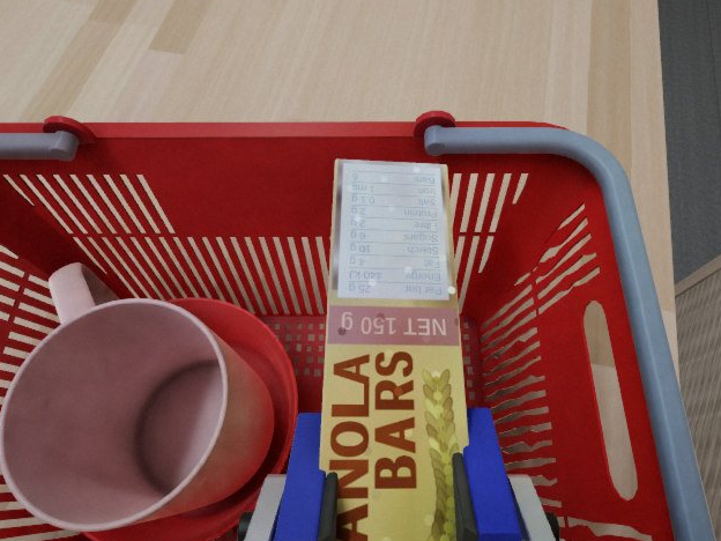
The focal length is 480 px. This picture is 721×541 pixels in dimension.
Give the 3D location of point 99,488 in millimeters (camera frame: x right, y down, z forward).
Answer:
(-111, 93, 212)

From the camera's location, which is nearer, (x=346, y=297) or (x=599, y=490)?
(x=346, y=297)

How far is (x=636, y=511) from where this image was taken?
0.143 meters

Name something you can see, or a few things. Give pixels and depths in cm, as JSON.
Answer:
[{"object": "pink mug", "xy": [83, 451], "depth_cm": 21.8}, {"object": "red basket", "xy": [224, 193], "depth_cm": 21.2}]

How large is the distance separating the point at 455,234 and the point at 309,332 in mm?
116

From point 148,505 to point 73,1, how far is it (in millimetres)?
433

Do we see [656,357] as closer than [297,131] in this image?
Yes

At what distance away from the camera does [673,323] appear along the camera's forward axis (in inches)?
11.35

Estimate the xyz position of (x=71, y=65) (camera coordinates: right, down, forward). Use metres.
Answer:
(-0.237, -0.169, 0.399)

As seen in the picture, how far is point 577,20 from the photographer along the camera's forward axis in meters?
0.397

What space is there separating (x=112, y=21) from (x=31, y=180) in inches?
11.14

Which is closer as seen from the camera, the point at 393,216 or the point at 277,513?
the point at 277,513

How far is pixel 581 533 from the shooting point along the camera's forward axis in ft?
0.560

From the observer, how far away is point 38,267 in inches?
9.53

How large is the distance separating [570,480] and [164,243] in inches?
10.90

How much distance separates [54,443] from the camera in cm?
20.1

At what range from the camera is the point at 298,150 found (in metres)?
0.191

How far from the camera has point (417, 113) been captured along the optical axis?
36.3 centimetres
